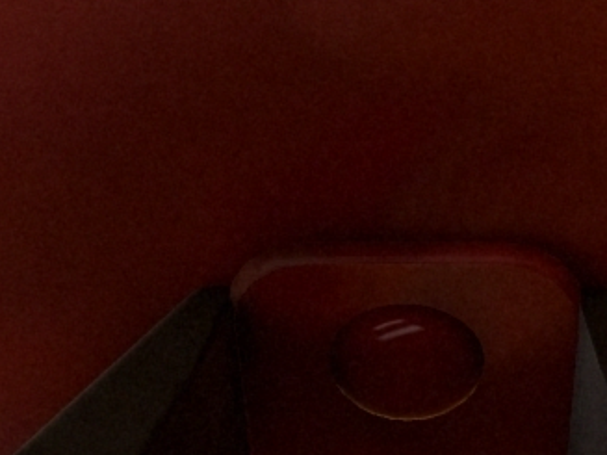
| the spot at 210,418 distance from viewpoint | 9 cm |
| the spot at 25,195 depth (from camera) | 10 cm |
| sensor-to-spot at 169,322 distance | 10 cm |
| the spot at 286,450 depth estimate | 11 cm |
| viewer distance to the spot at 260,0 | 9 cm |
